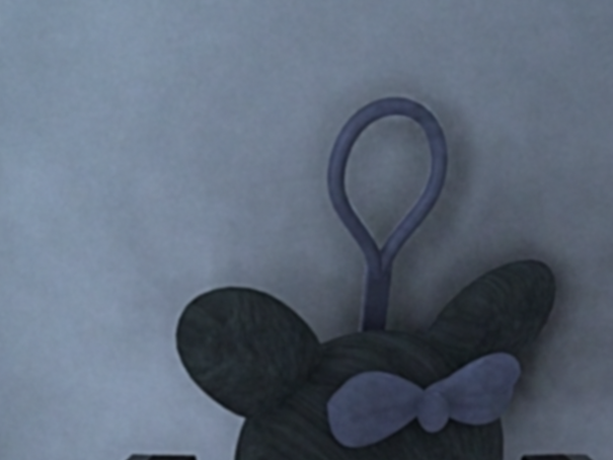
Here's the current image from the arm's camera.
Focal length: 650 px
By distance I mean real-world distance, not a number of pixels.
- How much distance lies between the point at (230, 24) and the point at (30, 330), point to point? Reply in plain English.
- I'd say 0.109 m.
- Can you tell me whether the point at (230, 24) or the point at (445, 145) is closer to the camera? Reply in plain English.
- The point at (445, 145) is nearer.
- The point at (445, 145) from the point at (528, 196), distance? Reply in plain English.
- About 0.033 m.
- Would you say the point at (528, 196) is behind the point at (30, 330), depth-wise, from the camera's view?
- no
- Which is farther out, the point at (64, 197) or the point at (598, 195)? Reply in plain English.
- Looks like the point at (64, 197).
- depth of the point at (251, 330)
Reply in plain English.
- The camera is 0.121 m from the point at (251, 330).
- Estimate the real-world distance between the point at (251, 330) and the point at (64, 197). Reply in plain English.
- Somewhere around 0.092 m.
